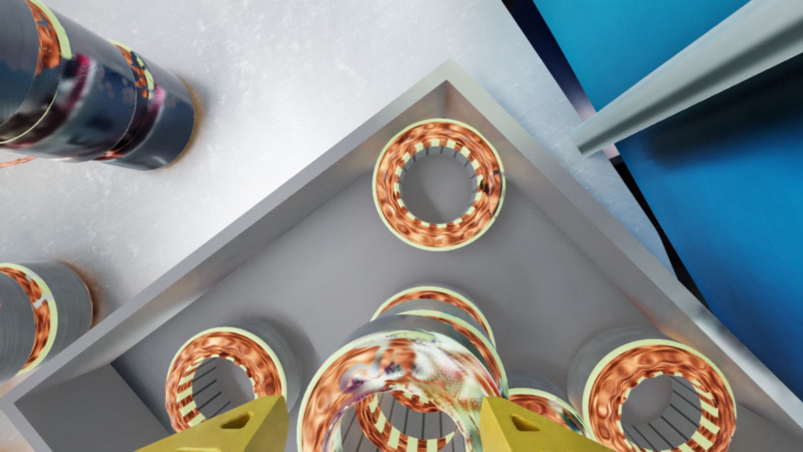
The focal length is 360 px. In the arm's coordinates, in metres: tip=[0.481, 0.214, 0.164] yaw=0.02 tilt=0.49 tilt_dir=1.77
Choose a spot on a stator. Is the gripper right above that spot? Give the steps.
Stator: at (274, 354)
Where the gripper would land: (421, 277)
Offset right in the picture ≈ -0.128 m
Offset up in the picture ≈ -0.062 m
Picture right, in the arm's axes = (cos(yaw), sin(yaw)) = (cos(0.02), sin(0.02)) = (1.000, 0.020)
Picture up, in the arm's axes = (-sin(yaw), cos(yaw)) = (-0.020, 1.000)
Move = offset right * picture right + offset up * picture up = -0.128 * (1.000, 0.020) + (-0.062) * (-0.020, 1.000) = (-0.127, -0.065) m
Goal = tip + move = (0.481, 0.214) + (-0.127, -0.065) = (0.354, 0.149) m
Length of the move = sqrt((-0.127)^2 + (-0.065)^2) = 0.143 m
Lined up (within 0.02 m)? 0.143 >= 0.02, so no
